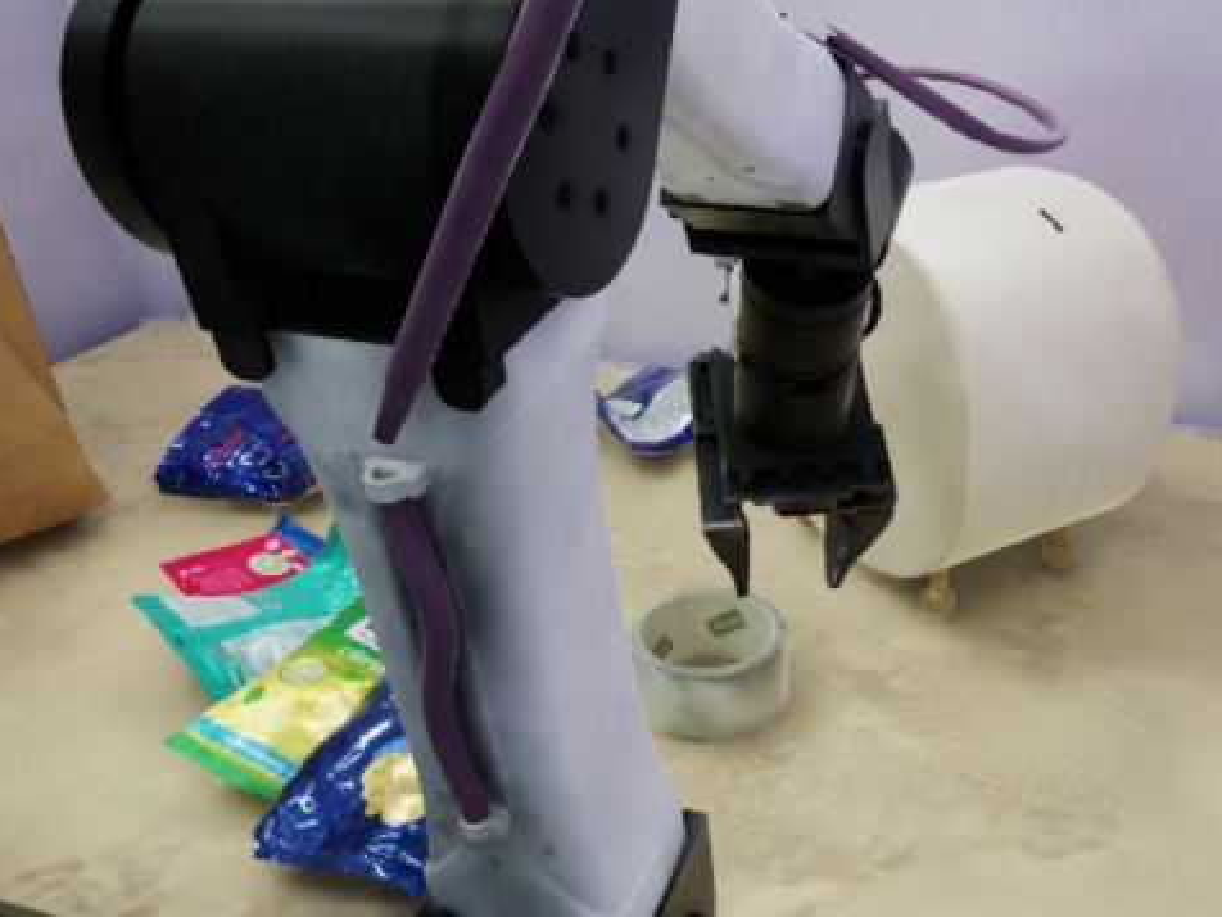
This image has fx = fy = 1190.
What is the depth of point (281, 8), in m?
0.204
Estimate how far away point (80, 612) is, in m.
0.774
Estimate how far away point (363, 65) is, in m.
0.197
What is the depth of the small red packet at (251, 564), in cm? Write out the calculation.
Real size ≈ 8.3 cm
Edge pixels: (174, 585), (297, 552)
Size in pixels = √((297 − 174)² + (585 − 552)²) = 127 px
Distance from the camera = focal length × real size ÷ size in pixels = 1190 × 8.3 ÷ 127 = 77.8 cm
